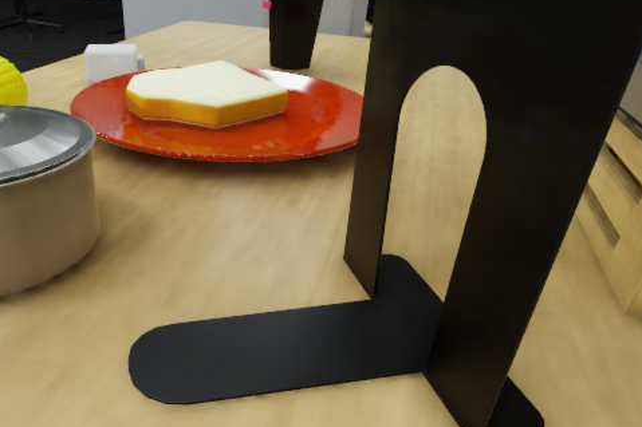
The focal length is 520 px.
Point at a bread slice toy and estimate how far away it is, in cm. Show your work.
Pixel: (224, 93)
Edge pixels: (127, 107), (279, 85)
Size in the image = √((279 − 127)² + (107 − 85)²) = 154 px
Physical size ≈ 13.3 cm
Distance = focal length × physical size ÷ size in the image = 520 × 13.3 ÷ 154 = 44.9 cm
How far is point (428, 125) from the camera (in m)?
0.480
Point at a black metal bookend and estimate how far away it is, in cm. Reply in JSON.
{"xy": [536, 91], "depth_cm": 13.4}
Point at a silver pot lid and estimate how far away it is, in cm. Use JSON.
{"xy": [43, 137], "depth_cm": 24.0}
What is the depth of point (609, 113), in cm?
11.4
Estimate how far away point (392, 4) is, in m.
0.193
